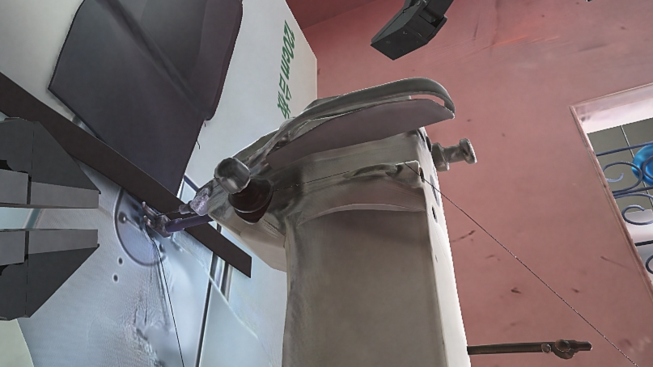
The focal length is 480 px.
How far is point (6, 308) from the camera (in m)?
0.12
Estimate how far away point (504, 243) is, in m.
0.76
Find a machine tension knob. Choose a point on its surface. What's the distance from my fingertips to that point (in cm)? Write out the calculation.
Where the fingertips would meet: at (58, 218), depth ≈ 16.1 cm
Machine tension knob: at (231, 175), depth ≈ 25.5 cm
Forward = object depth - fingertip depth = 25.5 - 16.1 = 9.4 cm
Right of the fingertips ≈ 5.0 cm
Down from the fingertips ≈ -1.6 cm
Total distance = √(forward² + right² + down²) = √(9.4² + 5.0² + (-1.6)²) = 10.8 cm
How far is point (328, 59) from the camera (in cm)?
125.2
